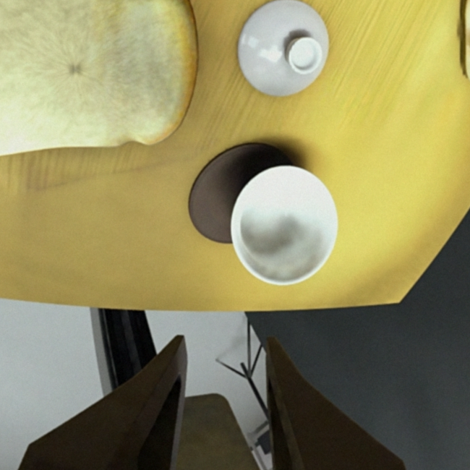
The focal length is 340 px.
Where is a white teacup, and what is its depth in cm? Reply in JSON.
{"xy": [278, 207], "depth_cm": 29.0}
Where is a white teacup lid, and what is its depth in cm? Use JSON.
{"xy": [282, 32], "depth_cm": 20.0}
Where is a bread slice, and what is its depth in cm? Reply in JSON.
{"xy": [40, 32], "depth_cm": 12.8}
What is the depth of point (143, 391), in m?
0.077
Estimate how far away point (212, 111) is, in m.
0.232
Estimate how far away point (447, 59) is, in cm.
28.8
